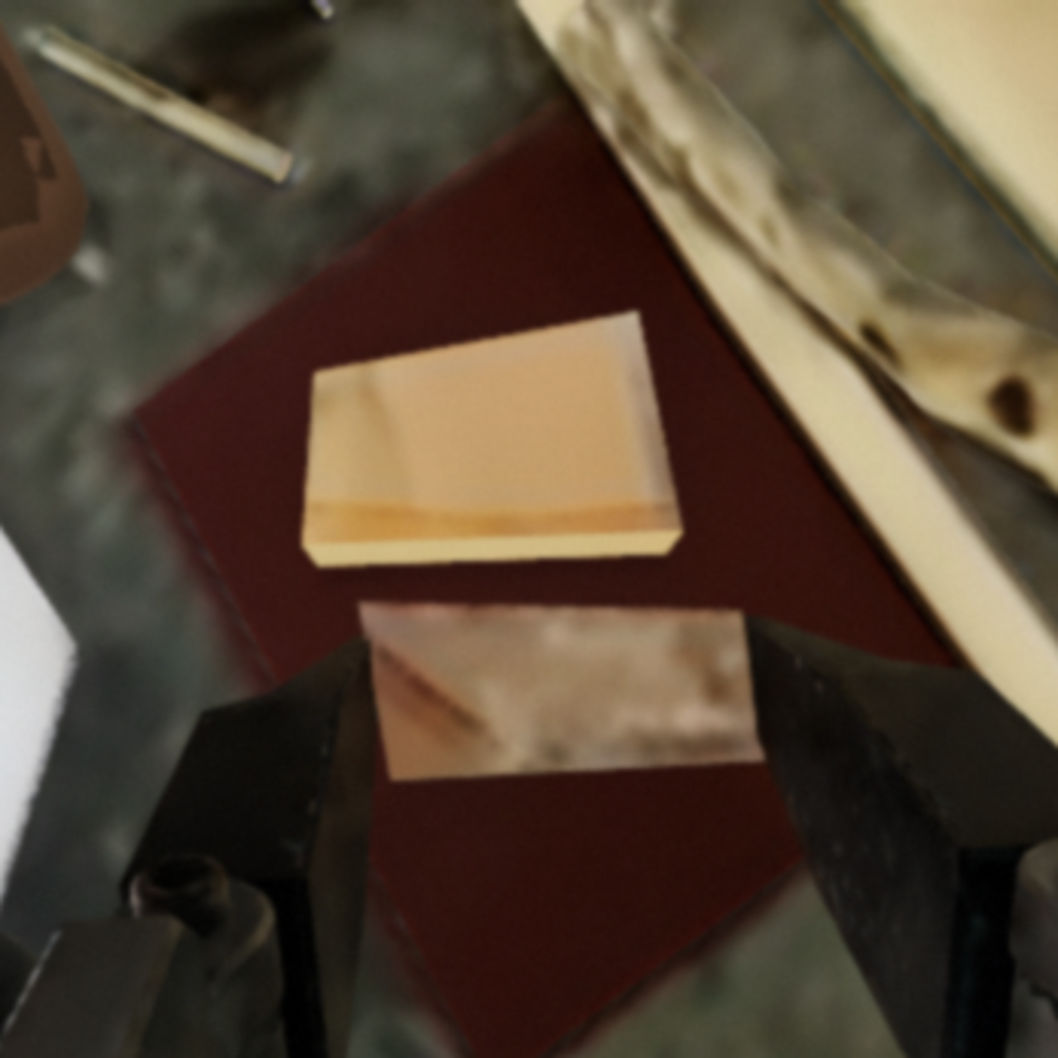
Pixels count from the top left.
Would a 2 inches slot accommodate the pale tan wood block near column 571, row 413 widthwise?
Yes.
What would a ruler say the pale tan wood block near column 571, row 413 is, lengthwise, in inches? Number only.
2
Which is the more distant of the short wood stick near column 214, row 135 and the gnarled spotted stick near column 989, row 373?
short wood stick
